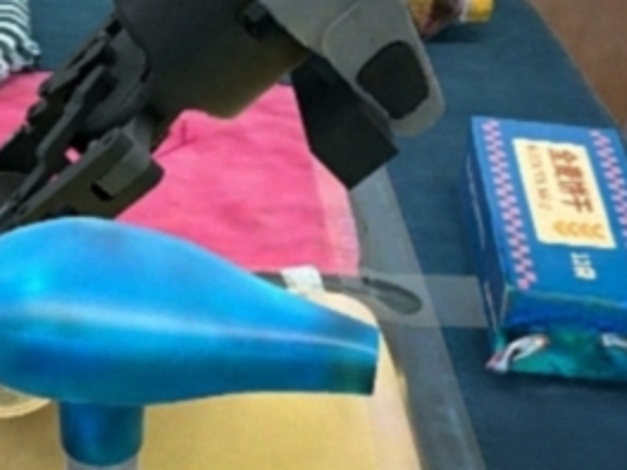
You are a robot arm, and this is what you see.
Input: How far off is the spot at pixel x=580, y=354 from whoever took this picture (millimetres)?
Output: 624 millimetres
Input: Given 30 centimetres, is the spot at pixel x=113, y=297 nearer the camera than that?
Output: Yes
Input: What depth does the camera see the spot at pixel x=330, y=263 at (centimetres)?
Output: 69.7 centimetres
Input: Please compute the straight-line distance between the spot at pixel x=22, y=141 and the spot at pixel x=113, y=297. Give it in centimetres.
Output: 40.2 centimetres
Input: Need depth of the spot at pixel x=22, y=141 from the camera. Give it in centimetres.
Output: 50.2 centimetres
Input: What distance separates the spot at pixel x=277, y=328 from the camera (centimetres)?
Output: 12.3 centimetres
